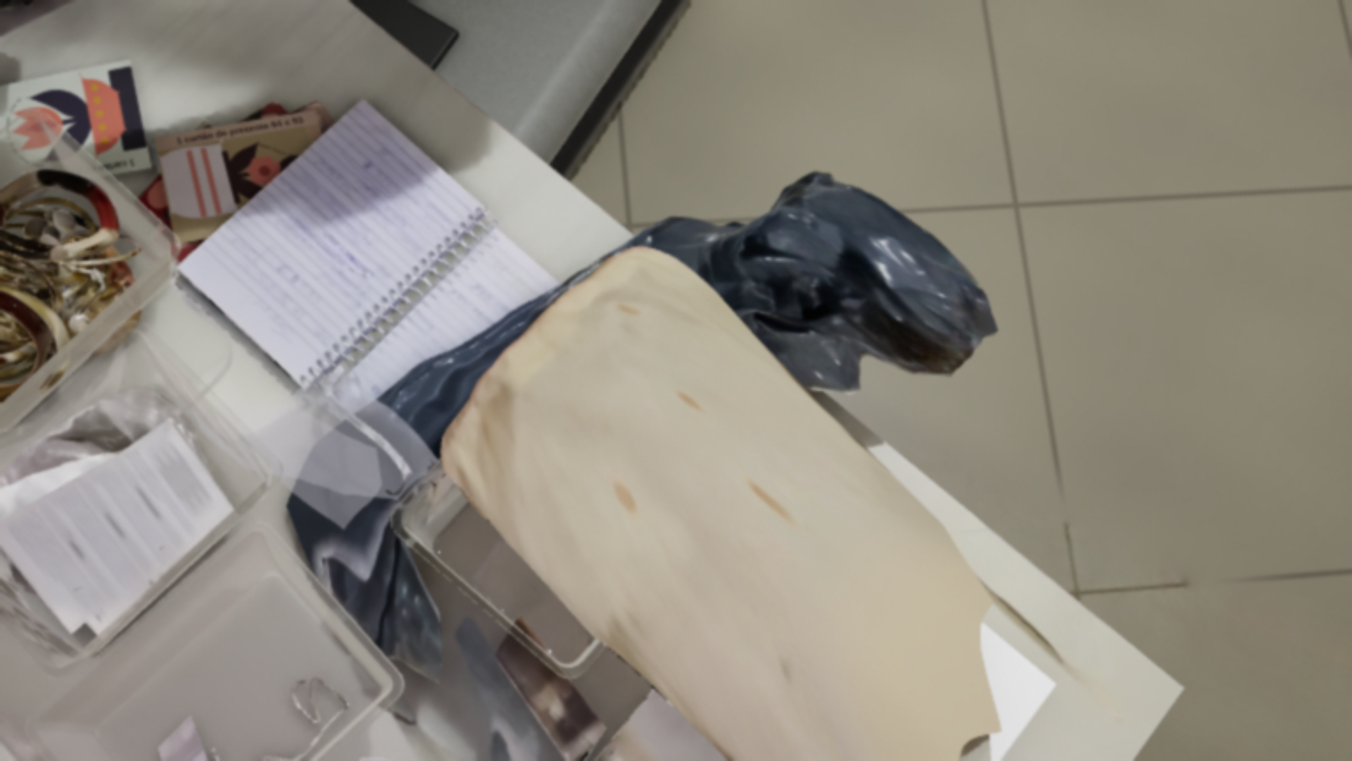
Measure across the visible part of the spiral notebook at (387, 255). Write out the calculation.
Actual span ≈ 14.5 cm
Edges: (274, 361), (462, 186)
Apparent span = √((462 − 274)² + (361 − 186)²) = 257 px
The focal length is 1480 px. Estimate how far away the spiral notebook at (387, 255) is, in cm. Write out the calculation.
Depth = focal length × actual span / apparent span = 1480 × 14.5 / 257 = 83.5 cm
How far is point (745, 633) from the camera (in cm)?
65.1
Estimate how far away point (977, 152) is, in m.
1.731
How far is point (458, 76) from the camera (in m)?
1.485
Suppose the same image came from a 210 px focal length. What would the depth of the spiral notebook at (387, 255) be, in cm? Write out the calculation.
Depth = focal length × actual span / apparent span = 210 × 14.5 / 257 = 11.8 cm
